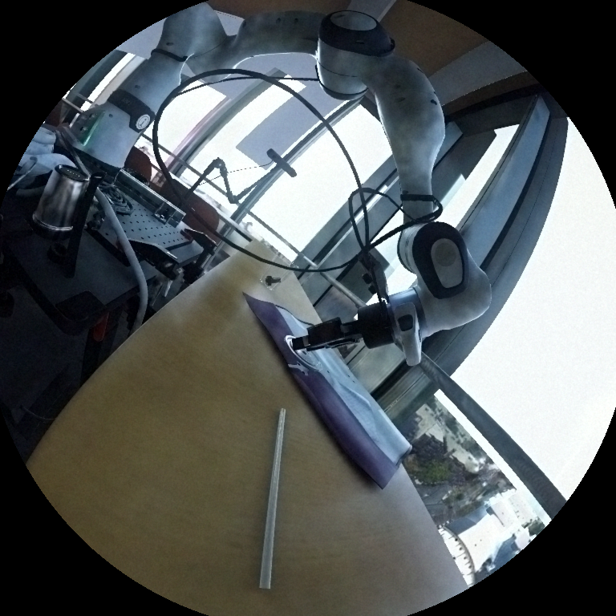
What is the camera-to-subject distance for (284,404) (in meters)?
0.26

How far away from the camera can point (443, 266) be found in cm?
26.3

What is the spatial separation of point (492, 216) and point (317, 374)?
0.84 m

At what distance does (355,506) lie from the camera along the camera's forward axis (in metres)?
0.17

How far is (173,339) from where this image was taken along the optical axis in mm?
208

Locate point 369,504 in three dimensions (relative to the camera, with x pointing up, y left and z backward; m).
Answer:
(-0.229, -0.071, -0.180)

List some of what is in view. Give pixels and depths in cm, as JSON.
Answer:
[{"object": "grey cable", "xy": [112, 192], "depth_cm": 27.7}, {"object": "white straw", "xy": [268, 532], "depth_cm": 9.5}, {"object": "light grey-blue cable", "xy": [144, 287], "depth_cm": 22.0}, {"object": "metal cup", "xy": [69, 225], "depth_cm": 13.7}]

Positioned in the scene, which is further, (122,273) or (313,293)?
(313,293)

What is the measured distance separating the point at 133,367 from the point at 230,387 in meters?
0.11

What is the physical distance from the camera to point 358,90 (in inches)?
10.66

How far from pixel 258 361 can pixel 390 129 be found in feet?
1.34

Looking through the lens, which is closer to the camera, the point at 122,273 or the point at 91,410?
the point at 91,410

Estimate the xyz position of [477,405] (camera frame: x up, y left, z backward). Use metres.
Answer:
(-0.199, -0.346, -0.331)

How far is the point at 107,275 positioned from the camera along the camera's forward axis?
182 millimetres

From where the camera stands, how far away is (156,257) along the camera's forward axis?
243 mm

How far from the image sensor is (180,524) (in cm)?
6.9

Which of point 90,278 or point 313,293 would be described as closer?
point 90,278

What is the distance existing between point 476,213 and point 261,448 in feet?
2.92
